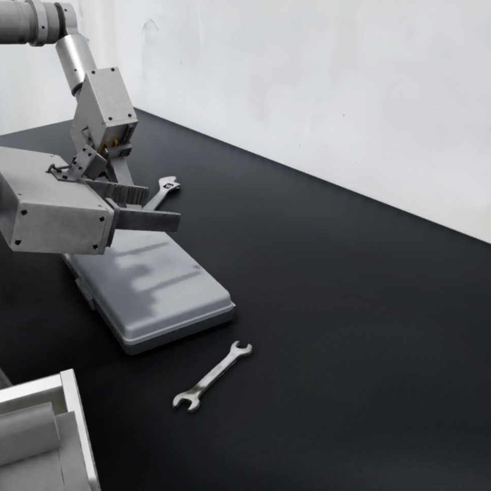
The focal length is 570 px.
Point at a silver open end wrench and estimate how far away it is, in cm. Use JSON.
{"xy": [237, 352], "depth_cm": 56.6}
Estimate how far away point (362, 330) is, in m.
0.60
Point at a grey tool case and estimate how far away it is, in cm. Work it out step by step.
Position in the image: (166, 281)
Endpoints: (92, 309), (198, 263)
Apparent size = √((198 − 92)² + (309 − 263)²) = 116 px
Actual size ≈ 13.0 cm
Depth = focal length × actual size ÷ apparent size = 570 × 13.0 ÷ 116 = 63.9 cm
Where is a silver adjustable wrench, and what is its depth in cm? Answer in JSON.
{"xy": [166, 185], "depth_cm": 92.1}
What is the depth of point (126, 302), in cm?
58.8
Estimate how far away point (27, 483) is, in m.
0.23
